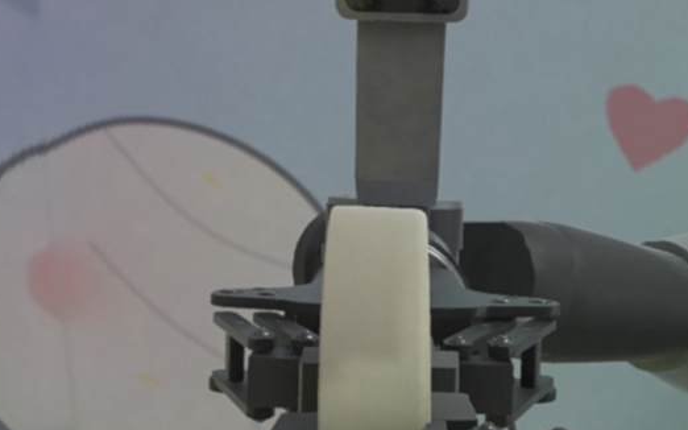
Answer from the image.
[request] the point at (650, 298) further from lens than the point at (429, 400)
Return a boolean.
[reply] true
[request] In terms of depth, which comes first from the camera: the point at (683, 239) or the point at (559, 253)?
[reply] the point at (559, 253)
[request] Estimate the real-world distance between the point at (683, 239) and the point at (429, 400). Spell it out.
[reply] four hundred forty-nine millimetres
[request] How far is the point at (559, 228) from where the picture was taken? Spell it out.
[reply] five hundred twenty-six millimetres
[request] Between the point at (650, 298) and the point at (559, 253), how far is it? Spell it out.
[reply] fifty-seven millimetres
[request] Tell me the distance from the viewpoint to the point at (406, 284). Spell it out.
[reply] one hundred seventy-seven millimetres
